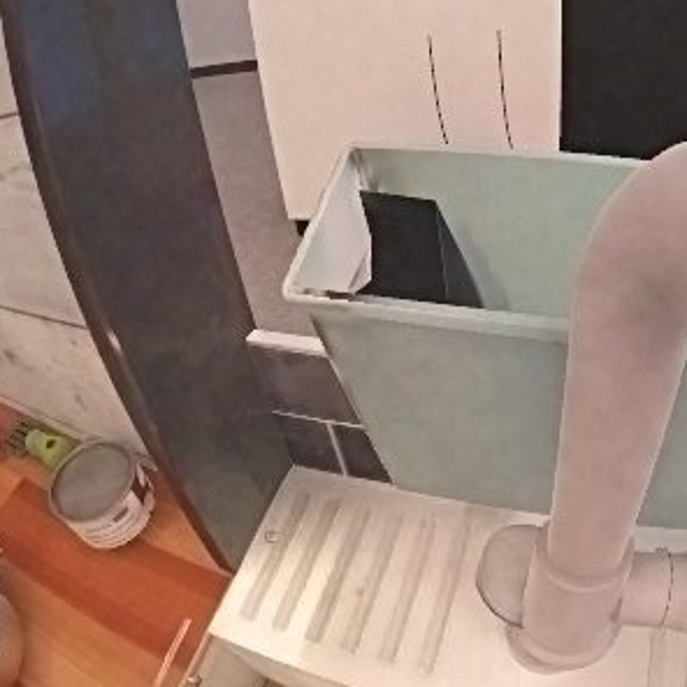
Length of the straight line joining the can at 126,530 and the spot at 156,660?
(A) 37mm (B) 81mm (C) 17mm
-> (B) 81mm
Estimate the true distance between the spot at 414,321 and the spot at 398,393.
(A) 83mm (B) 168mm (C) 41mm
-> (C) 41mm
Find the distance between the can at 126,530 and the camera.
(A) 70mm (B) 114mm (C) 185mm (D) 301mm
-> (D) 301mm
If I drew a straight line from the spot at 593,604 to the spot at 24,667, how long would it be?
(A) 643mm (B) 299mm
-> (B) 299mm
